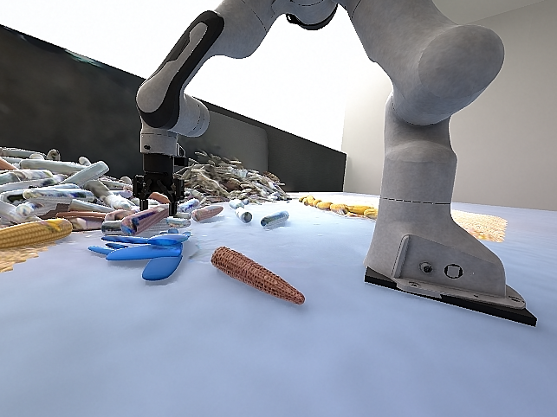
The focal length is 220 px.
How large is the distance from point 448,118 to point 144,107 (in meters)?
0.575

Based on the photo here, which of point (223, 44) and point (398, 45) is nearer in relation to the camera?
point (398, 45)

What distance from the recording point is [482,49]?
28.0cm

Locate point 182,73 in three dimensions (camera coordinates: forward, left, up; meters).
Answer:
(0.402, 0.191, 0.264)

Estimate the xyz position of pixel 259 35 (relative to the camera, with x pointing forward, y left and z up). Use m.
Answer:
(0.460, 0.046, 0.378)

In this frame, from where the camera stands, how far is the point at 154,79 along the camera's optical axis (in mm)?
403

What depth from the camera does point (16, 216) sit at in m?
0.456

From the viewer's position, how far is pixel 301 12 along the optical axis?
458mm

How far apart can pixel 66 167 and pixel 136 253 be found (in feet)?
2.001

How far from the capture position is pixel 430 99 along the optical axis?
325mm

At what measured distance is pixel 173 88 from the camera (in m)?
0.405

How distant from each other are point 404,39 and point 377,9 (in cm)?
8.1

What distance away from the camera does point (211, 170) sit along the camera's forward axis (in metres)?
1.680

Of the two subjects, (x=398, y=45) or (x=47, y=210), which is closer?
(x=398, y=45)

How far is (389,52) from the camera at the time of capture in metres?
0.369

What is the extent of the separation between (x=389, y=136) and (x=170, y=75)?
448 mm

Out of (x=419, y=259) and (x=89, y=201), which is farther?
(x=89, y=201)
